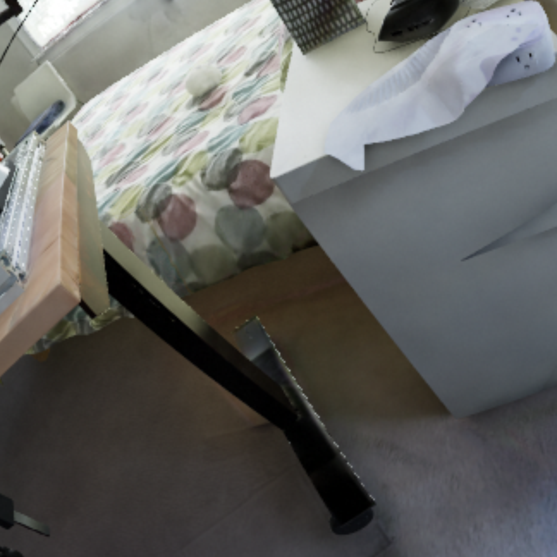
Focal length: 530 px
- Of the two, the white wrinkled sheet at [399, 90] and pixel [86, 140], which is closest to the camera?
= white wrinkled sheet at [399, 90]
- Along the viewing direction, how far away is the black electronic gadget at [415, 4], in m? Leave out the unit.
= 0.58
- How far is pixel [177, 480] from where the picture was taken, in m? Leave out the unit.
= 1.33
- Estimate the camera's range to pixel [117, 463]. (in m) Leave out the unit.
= 1.50
